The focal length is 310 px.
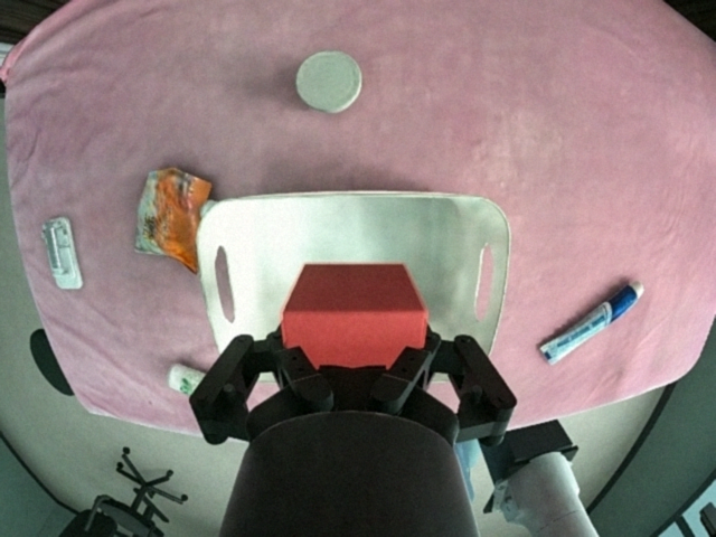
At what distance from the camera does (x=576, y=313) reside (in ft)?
1.18

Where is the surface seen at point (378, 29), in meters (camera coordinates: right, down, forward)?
(0.021, -0.241, 0.254)

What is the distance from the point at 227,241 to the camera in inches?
10.48

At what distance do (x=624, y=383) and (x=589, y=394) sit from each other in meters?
0.10

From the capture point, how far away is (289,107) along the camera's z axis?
282 mm

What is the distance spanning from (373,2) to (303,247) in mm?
275

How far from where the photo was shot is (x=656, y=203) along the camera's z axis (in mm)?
305

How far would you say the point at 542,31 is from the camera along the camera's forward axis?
243mm

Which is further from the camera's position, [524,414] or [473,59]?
[524,414]

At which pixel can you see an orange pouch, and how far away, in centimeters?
(182, 203), 28.8 centimeters

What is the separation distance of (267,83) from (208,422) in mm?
301

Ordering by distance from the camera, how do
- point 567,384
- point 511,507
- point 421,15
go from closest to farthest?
point 421,15
point 567,384
point 511,507

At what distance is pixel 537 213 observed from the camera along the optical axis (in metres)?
0.32

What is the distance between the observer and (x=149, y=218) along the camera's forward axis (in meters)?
0.28

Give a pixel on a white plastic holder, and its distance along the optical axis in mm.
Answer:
[56,244], 306 mm

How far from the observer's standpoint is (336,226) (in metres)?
0.32

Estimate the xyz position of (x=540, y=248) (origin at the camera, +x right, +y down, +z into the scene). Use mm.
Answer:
(217, -23, 331)

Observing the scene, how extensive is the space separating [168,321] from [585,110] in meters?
0.59

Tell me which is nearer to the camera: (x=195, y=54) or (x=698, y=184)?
(x=195, y=54)
